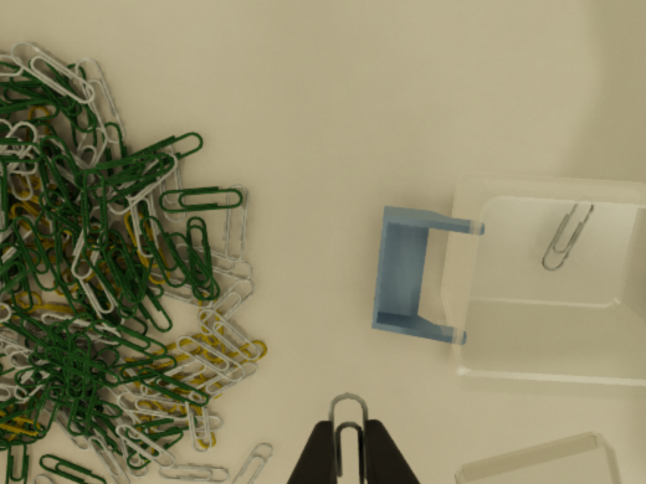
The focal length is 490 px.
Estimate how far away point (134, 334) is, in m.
0.176
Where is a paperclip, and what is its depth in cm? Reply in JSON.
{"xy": [357, 426], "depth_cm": 9.8}
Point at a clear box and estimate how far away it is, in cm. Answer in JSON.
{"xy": [598, 317], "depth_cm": 17.4}
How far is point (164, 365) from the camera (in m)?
0.185
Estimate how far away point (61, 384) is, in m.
0.186
